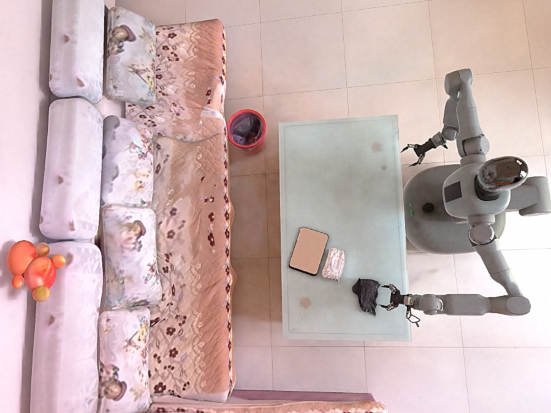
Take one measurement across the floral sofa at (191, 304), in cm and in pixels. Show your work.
Physical size ≈ 157.7 cm
Endpoints: (191, 400), (192, 142)
Size in pixels = √((192 − 191)² + (400 − 142)²) = 258 px
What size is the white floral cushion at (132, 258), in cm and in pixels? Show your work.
Physical size ≈ 59.2 cm
Endpoints: (131, 207), (133, 306)
Size in pixels = √((133 − 131)² + (306 − 207)²) = 99 px
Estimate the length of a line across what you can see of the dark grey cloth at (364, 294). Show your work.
Physical size ≈ 18.1 cm
Endpoints: (363, 311), (367, 278)
Size in pixels = √((367 − 363)² + (311 − 278)²) = 33 px
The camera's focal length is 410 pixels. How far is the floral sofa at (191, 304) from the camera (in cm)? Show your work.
Depth = focal length × physical size ÷ size in pixels = 410 × 157.7 ÷ 258 = 250.6 cm
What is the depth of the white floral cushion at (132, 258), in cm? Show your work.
Depth = focal length × physical size ÷ size in pixels = 410 × 59.2 ÷ 99 = 245.2 cm
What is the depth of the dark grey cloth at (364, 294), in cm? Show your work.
Depth = focal length × physical size ÷ size in pixels = 410 × 18.1 ÷ 33 = 224.9 cm
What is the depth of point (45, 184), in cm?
219.7
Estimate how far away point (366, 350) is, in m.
2.648
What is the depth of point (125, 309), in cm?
238.1
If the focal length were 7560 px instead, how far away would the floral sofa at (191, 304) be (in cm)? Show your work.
Depth = focal length × physical size ÷ size in pixels = 7560 × 157.7 ÷ 258 = 4621.0 cm
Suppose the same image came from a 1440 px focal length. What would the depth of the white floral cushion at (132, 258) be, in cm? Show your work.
Depth = focal length × physical size ÷ size in pixels = 1440 × 59.2 ÷ 99 = 861.1 cm
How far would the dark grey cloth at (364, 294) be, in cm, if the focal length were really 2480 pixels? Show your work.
Depth = focal length × physical size ÷ size in pixels = 2480 × 18.1 ÷ 33 = 1360.2 cm
